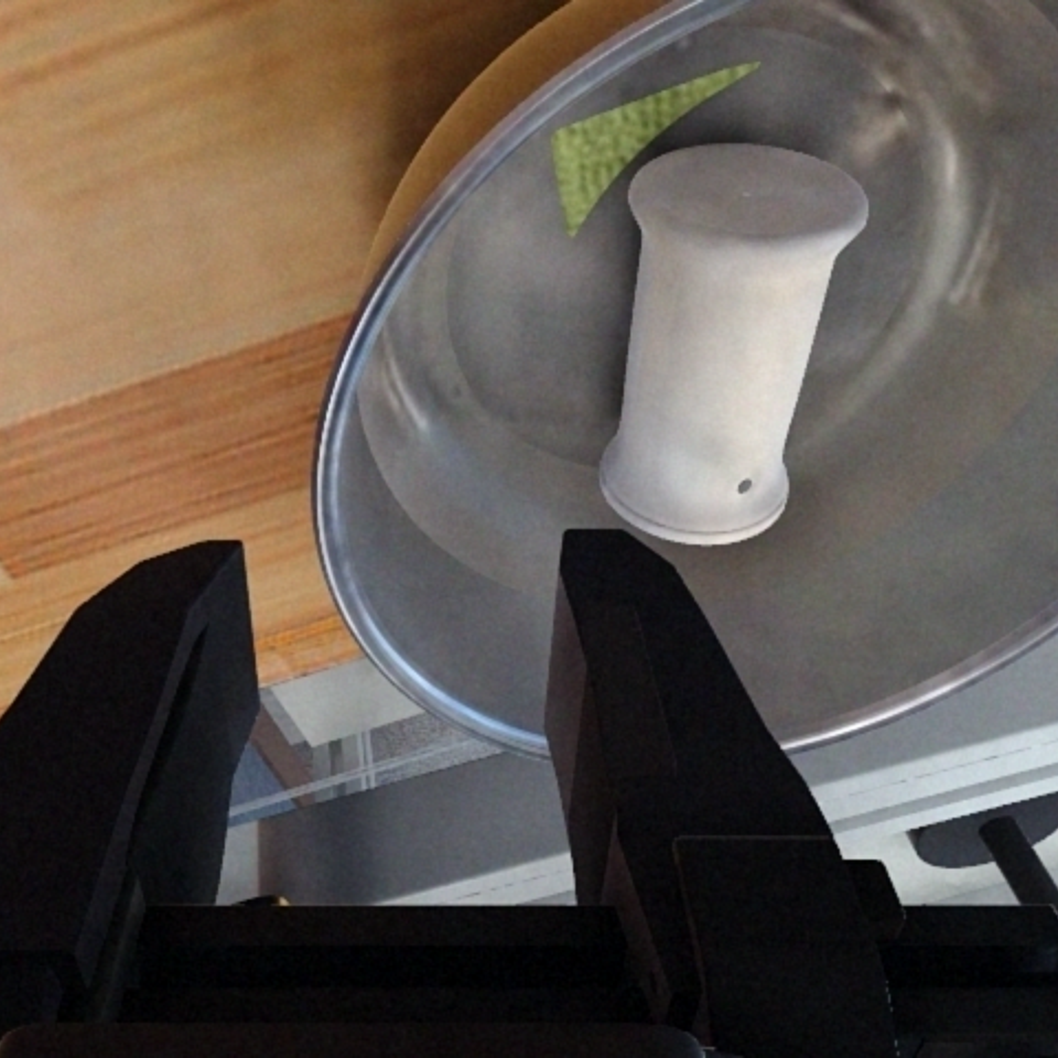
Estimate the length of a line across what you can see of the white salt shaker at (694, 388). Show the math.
Real span ≈ 5.7 cm
Endpoints: (653, 535), (764, 145)
Apparent span = √((764 − 653)² + (535 − 145)²) = 405 px
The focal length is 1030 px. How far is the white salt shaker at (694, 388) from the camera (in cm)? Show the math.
Distance = focal length × real span ÷ apparent span = 1030 × 5.7 ÷ 405 = 14.5 cm
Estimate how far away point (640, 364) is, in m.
0.15
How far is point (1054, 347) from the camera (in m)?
0.16
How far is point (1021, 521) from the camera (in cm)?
16.1
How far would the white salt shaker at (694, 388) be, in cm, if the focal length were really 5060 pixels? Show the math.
Distance = focal length × real span ÷ apparent span = 5060 × 5.7 ÷ 405 = 71.2 cm
